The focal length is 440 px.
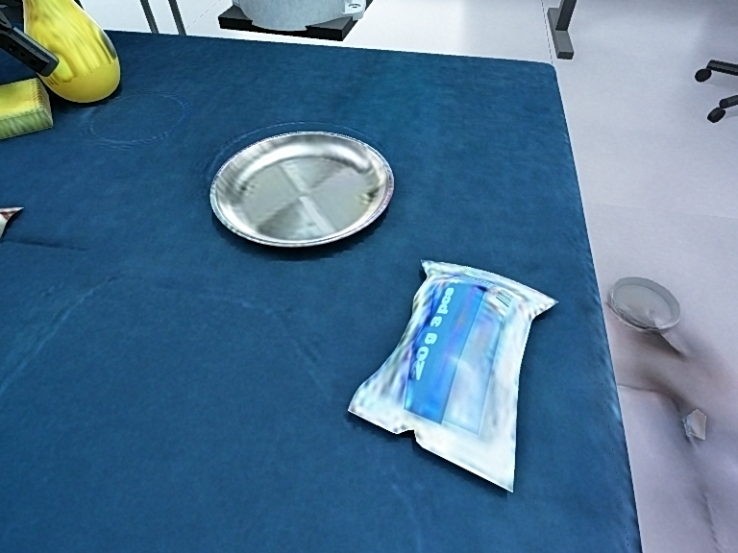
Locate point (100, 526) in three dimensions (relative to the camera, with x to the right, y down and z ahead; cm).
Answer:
(-12.3, 11.5, 19.9)

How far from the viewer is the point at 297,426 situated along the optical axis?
229 mm

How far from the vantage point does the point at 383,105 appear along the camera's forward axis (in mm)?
444

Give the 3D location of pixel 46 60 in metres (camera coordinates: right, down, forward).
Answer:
(-0.289, -0.193, 0.390)

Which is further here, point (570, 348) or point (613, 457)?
point (570, 348)

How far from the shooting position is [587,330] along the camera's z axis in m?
0.266

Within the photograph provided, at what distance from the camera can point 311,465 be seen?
0.710 ft

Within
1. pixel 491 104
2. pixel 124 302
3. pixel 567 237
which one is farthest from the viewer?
pixel 491 104

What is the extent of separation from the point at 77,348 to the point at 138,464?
0.089 metres

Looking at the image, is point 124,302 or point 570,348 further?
point 124,302

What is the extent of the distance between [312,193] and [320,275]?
0.087 m

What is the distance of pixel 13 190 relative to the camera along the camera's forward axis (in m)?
0.358

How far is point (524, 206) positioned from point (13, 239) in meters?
0.385

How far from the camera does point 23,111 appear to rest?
15.76 inches

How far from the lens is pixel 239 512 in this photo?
20.3 centimetres

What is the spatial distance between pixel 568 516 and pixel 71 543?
22.6 cm

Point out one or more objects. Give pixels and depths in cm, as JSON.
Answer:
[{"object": "silver metal plate", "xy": [267, 201], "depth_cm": 34.5}]

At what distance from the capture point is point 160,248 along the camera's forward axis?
1.030ft
